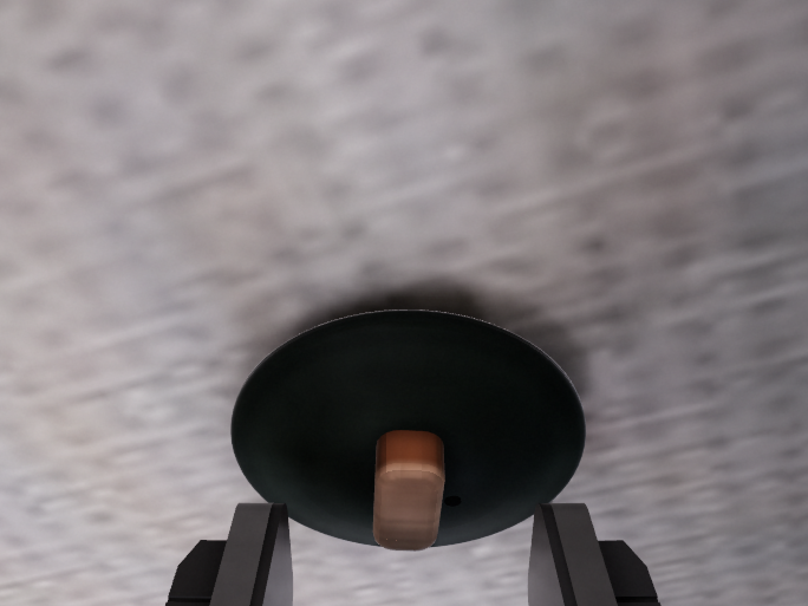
| end effector aim correction toward the surface at (x=694, y=152) (meters) | 0.041 to the right and 0.054 up |
| TCP to the dark round disc along tool axis (meters) | 0.016 |
| left-right and up-down from the tool axis to the dark round disc (meters) | 0.001 to the right and 0.010 up |
| gripper advance to level with the surface at (x=694, y=152) (meters) | 0.029 |
| the surface at (x=440, y=121) forward offset from fingertips along the gripper's axis (meters) | 0.028 |
| the surface at (x=440, y=121) alignment move from the gripper axis (meters) | 0.004 to the right and 0.059 up |
